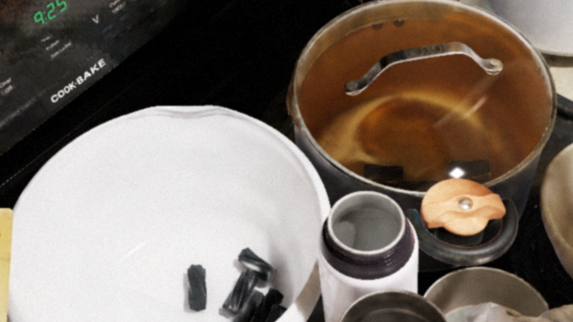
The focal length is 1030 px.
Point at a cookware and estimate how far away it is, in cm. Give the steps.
Pixel: (454, 108)
Endpoints: (295, 114), (552, 76)
Size in pixels = √((552 − 295)² + (114 − 76)²) = 260 px
Physical size ≈ 22.7 cm
Depth = focal length × physical size ÷ size in pixels = 1030 × 22.7 ÷ 260 = 89.9 cm
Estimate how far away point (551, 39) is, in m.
1.115
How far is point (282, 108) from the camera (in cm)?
110.3
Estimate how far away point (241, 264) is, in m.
0.973
